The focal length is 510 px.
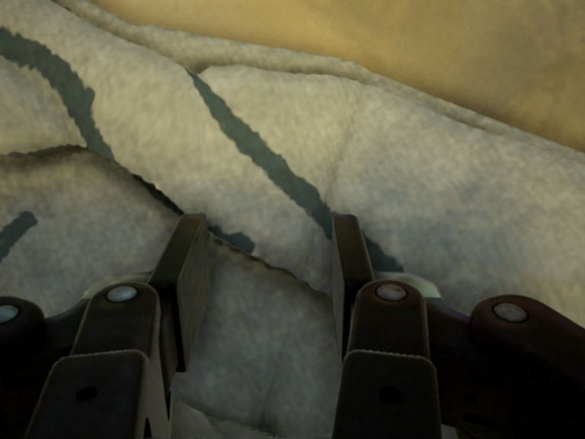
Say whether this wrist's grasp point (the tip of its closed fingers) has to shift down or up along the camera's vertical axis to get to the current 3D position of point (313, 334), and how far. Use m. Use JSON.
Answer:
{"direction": "down", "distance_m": 0.024}

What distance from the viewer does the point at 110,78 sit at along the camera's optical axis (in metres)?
0.149

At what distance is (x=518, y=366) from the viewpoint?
0.251ft

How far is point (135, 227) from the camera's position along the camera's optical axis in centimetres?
14.8

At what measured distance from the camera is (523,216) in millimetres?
137

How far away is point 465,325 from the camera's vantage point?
0.089 m

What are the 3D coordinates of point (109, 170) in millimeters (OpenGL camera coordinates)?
(-56, 15, -155)

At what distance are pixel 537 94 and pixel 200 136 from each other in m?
0.108

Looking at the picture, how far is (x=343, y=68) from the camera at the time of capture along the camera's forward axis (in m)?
0.172

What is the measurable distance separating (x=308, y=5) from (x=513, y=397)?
15.8 cm

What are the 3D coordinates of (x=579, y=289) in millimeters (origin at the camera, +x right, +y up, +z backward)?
(72, -18, -129)

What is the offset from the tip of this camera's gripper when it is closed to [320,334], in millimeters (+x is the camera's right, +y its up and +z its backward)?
(14, -24, -3)

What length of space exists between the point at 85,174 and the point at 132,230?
0.077 feet

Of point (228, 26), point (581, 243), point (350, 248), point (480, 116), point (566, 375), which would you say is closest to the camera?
point (566, 375)

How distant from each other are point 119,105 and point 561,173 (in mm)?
125

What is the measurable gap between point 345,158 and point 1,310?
10.0 centimetres

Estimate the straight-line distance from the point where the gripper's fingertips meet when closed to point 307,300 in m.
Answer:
0.019

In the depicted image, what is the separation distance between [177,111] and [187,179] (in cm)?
2.1

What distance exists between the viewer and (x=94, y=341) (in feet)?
0.247

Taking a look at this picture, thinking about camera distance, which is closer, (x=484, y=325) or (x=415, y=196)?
(x=484, y=325)

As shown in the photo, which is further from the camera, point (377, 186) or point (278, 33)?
point (278, 33)

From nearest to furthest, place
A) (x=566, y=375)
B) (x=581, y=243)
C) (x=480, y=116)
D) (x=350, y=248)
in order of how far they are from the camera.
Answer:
(x=566, y=375) → (x=350, y=248) → (x=581, y=243) → (x=480, y=116)

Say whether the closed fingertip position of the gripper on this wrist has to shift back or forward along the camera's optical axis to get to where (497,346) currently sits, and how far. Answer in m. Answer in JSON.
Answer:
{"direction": "back", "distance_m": 0.057}

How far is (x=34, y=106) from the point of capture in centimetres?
14.8

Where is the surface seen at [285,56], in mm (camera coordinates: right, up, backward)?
(-2, 54, -170)

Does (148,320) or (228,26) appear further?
(228,26)

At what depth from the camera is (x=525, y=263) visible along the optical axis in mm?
132
